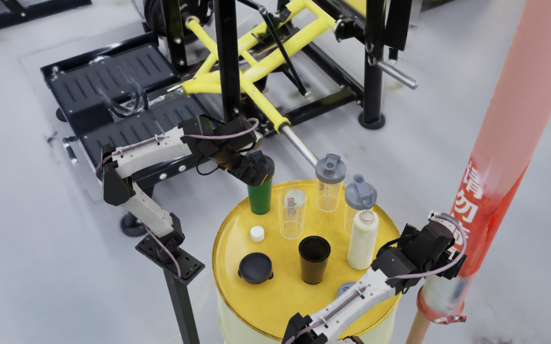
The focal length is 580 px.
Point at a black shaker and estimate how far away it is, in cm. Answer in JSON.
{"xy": [310, 255], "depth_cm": 167.5}
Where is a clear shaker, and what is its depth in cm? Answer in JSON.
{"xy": [295, 210], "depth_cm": 164.9}
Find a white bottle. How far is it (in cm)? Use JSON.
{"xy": [365, 242], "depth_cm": 158.9}
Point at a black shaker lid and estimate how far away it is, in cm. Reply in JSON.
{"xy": [253, 271], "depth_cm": 165.5}
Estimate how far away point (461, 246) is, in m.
1.434
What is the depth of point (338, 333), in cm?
112.3
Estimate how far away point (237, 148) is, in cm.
142.0
